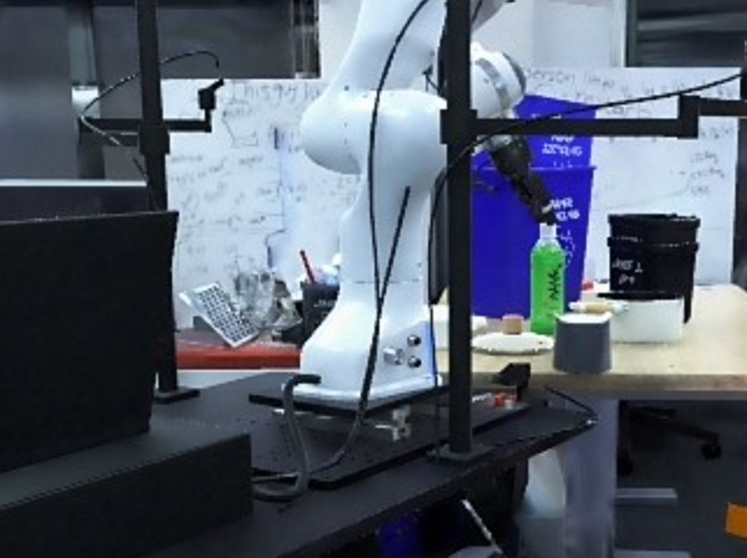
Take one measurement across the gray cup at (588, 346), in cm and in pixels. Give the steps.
Real span ≈ 9.0 cm
Edge pixels: (554, 346), (611, 346)
Span in pixels = 611 − 554 = 57 px
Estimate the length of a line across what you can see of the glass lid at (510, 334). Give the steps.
Real span ≈ 11.7 cm
Edge pixels: (479, 334), (546, 334)
Span in pixels = 546 − 479 = 67 px
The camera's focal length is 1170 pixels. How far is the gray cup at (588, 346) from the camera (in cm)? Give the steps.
Depth = focal length × real span ÷ span in pixels = 1170 × 9.0 ÷ 57 = 184.7 cm
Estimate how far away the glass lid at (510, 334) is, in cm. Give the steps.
Depth = focal length × real span ÷ span in pixels = 1170 × 11.7 ÷ 67 = 204.3 cm
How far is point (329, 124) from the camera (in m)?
1.54
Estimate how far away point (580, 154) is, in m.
2.41
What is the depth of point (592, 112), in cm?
241.8
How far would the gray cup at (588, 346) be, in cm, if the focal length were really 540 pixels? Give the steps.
Depth = focal length × real span ÷ span in pixels = 540 × 9.0 ÷ 57 = 85.3 cm
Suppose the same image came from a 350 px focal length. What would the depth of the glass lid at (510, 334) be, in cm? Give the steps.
Depth = focal length × real span ÷ span in pixels = 350 × 11.7 ÷ 67 = 61.1 cm
